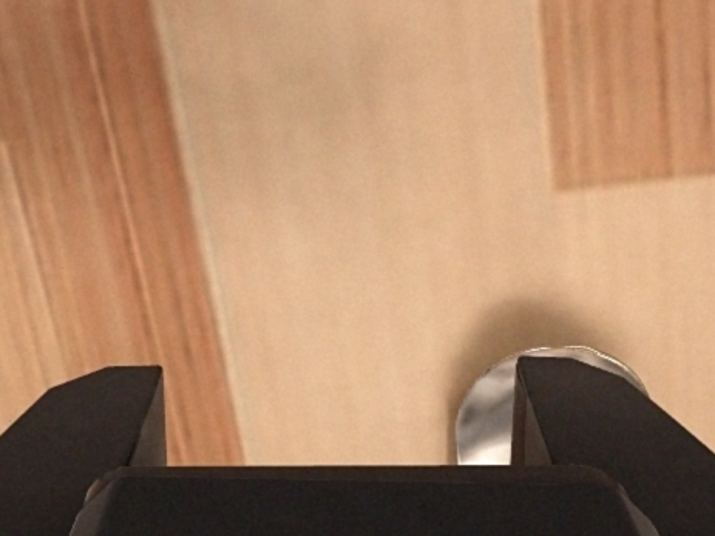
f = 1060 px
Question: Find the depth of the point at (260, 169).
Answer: 17.4 centimetres

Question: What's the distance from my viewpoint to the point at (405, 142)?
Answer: 17.1 centimetres

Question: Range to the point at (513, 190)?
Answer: 17.3 centimetres

